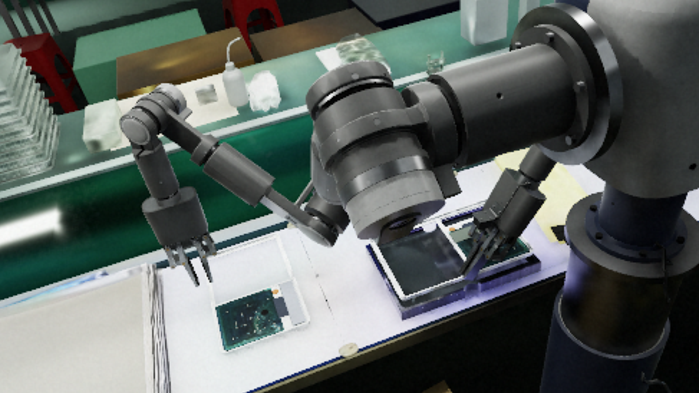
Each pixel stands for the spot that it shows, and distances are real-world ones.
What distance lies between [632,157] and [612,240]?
0.220 meters

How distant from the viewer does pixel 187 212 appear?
3.045 feet

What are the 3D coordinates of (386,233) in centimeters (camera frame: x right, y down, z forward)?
(3.7, 3.6, 54.8)

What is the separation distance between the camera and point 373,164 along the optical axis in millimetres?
503

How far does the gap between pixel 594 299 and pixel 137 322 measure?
807 mm

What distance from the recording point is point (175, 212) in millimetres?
920

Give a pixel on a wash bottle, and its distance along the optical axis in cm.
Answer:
[234, 85], 164.9 cm

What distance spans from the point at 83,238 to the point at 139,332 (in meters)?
0.410

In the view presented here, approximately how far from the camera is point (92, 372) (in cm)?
96.4

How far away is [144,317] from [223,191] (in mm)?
425

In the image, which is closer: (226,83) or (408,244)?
(408,244)

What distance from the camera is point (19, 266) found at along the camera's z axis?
1266 millimetres

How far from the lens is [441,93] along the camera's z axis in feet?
1.752

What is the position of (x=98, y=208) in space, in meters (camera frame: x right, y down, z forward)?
(-0.643, 0.031, 1.400)

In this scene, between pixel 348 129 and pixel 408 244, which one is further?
pixel 408 244

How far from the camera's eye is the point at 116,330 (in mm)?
1031

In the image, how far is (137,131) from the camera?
2.702ft

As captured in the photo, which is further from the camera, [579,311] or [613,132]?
[579,311]
